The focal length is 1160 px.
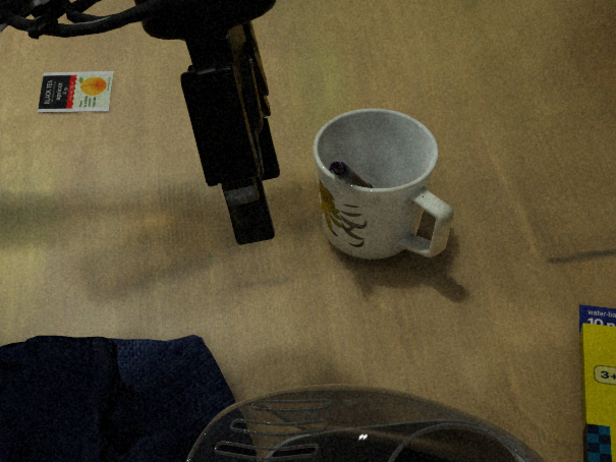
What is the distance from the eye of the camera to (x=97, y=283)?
0.907 m

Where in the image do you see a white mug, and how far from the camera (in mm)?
(402,162), 938 mm

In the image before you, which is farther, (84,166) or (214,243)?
(84,166)

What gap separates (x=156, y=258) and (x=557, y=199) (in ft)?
1.109

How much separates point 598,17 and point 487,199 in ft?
0.964

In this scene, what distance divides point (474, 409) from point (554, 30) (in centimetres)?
46.8

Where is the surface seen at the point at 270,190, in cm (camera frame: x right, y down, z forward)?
(-3.2, -3.4, 98.1)

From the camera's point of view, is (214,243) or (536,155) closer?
(214,243)

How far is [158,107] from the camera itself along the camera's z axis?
105.3cm

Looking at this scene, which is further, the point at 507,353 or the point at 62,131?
the point at 62,131

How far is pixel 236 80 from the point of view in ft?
1.908

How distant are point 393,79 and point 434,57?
0.053 m

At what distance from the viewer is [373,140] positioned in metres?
0.935

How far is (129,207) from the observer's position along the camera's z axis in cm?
96.5

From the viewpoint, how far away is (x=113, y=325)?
0.878 meters

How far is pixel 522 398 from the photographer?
835 mm

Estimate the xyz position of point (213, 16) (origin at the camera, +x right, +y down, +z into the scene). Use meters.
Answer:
(-0.048, -0.109, 0.597)

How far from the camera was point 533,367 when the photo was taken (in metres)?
0.855
